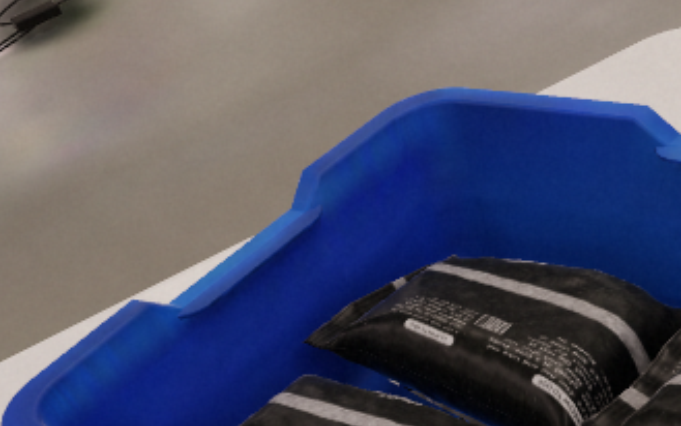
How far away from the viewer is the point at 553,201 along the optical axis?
554 millimetres

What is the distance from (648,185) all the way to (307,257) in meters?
0.132

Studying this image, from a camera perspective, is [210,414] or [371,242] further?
[371,242]

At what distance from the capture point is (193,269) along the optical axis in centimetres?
68.7

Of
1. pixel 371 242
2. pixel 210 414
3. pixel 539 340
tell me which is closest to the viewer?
pixel 539 340

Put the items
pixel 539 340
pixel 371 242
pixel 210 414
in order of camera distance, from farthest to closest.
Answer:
pixel 371 242 > pixel 210 414 > pixel 539 340

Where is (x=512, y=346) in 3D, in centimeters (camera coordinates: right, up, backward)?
(5.9, -4.6, -48.3)

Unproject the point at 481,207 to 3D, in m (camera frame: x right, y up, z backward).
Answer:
(0.058, 0.002, -0.583)

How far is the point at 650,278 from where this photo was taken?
0.536 metres

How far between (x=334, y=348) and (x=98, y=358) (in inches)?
3.44

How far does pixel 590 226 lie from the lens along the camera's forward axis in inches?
21.52

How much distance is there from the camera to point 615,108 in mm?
524

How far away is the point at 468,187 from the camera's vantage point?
0.583 meters

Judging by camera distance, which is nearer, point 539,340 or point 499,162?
point 539,340

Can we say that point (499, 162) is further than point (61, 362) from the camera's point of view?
Yes

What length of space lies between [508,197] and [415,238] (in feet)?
0.137

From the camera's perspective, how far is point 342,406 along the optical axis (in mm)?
486

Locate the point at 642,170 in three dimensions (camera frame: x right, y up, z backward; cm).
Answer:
(11.1, 1.6, -52.0)

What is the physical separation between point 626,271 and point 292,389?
5.48 inches

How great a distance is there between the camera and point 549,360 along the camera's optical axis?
1.552ft

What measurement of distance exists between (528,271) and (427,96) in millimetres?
99

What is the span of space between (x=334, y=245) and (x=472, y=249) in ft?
0.228

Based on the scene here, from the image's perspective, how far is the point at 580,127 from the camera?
1.747 feet
